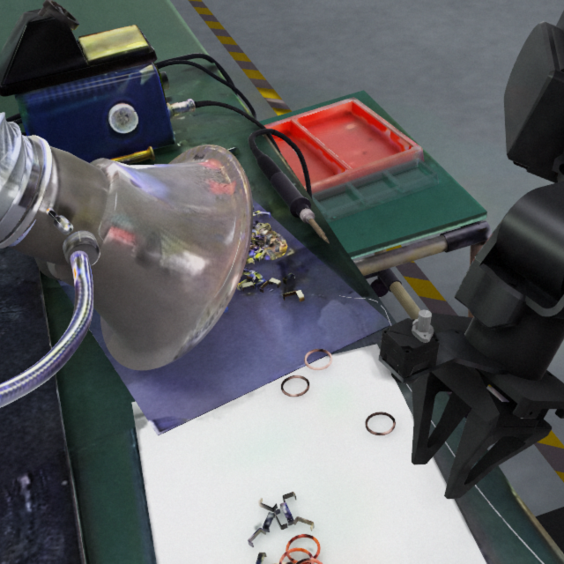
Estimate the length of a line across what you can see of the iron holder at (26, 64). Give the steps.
Actual size ≈ 8.8 cm
Opposite edges: (61, 6), (78, 80)
Size in the image = √((78 - 61)² + (80 - 6)²) = 76 px
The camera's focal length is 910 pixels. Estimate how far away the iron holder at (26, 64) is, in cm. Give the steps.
Distance from the camera = focal length × actual size / size in the image = 910 × 8.8 / 76 = 105.4 cm
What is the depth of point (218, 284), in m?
0.71
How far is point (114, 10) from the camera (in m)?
1.45
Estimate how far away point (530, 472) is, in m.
1.72
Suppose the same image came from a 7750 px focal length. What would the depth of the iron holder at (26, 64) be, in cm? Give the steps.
Distance from the camera = focal length × actual size / size in the image = 7750 × 8.8 / 76 = 897.4 cm
